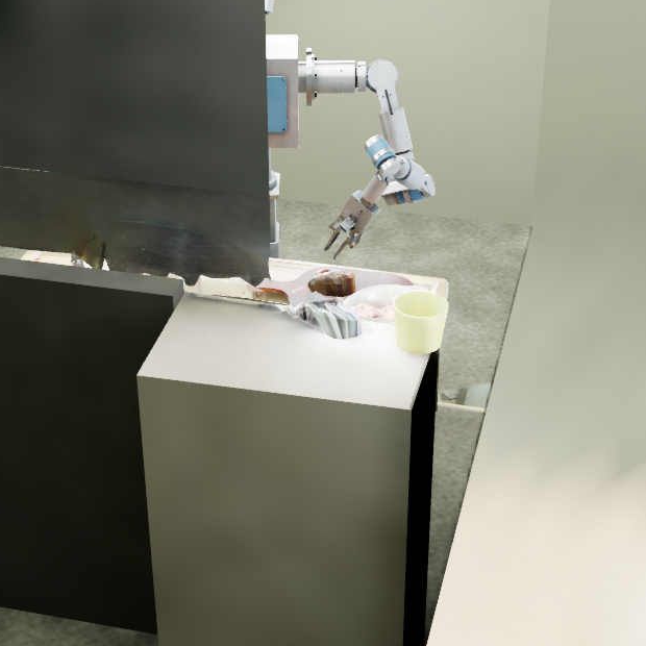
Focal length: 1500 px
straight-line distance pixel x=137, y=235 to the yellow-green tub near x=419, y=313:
0.8 m.
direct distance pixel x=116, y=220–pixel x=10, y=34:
0.5 m.
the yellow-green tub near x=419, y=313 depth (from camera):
3.7 m.
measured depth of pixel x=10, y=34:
3.6 m.
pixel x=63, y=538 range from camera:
4.3 m.
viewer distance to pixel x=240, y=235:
3.8 m.
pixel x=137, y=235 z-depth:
3.8 m.
